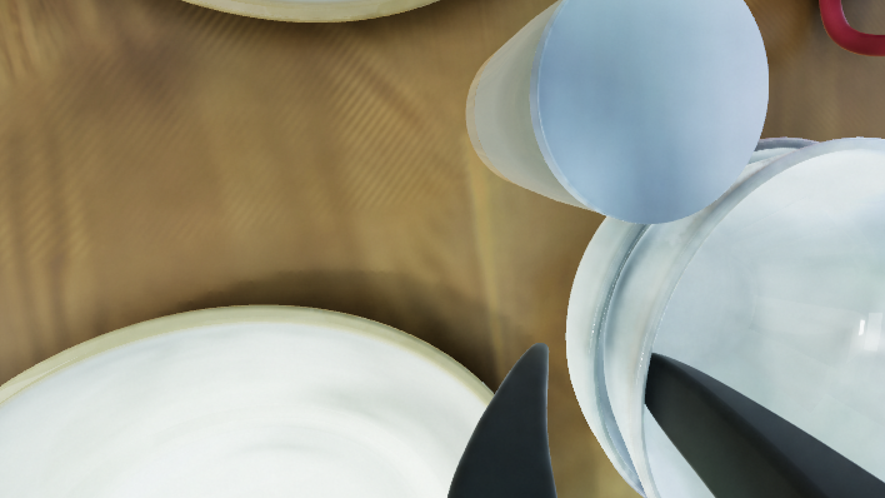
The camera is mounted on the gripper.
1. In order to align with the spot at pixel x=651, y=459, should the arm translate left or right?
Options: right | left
right
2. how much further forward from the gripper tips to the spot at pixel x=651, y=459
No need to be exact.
0.02 meters
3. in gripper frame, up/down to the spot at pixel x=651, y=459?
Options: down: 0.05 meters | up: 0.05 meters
down: 0.05 meters
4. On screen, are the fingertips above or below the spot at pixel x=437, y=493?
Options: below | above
above
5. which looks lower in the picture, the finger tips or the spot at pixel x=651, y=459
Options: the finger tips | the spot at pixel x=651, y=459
the spot at pixel x=651, y=459
